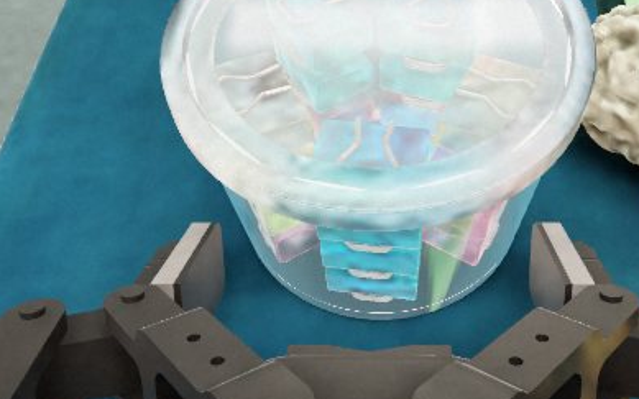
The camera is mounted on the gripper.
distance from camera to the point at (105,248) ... 22.2 centimeters
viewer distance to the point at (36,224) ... 22.9 centimeters
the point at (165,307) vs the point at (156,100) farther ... The point at (156,100)
